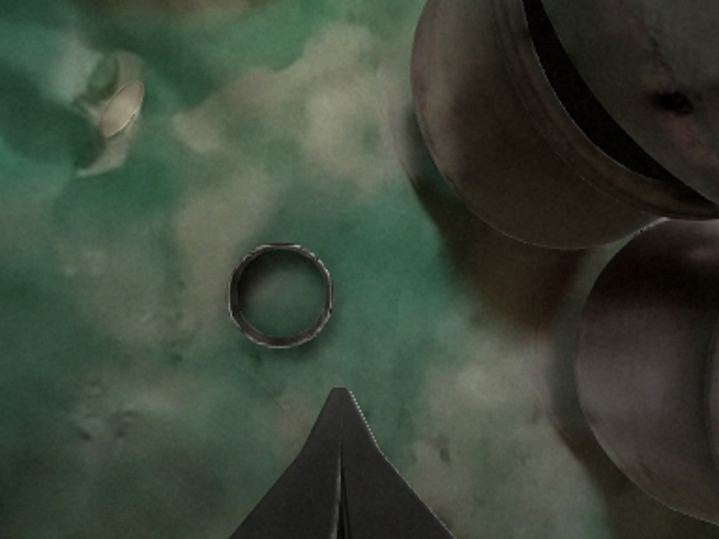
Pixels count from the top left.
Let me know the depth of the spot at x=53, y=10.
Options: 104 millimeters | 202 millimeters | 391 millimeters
202 millimeters
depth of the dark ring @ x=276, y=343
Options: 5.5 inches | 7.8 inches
7.8 inches
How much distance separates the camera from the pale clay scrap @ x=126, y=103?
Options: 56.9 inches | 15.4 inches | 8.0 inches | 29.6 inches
8.0 inches
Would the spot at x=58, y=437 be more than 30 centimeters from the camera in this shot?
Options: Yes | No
No
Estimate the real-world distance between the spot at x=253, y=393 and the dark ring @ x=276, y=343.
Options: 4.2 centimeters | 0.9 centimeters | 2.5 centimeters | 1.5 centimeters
4.2 centimeters
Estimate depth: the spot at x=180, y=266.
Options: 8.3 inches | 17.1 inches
8.3 inches
